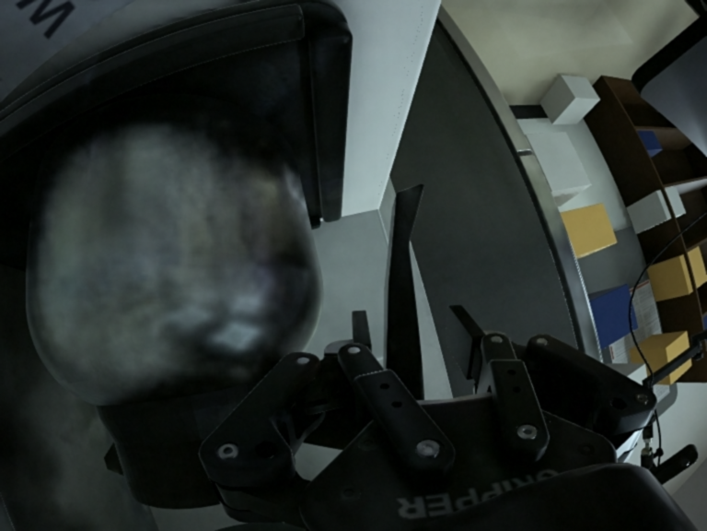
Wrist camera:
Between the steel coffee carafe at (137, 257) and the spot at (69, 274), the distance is 2.8 centimeters.
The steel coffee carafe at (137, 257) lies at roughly 8.9 centimeters from the camera.
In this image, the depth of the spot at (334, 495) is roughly 6.1 centimeters.
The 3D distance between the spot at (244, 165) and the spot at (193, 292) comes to 5.6 centimeters.
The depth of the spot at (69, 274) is 8.2 centimeters.
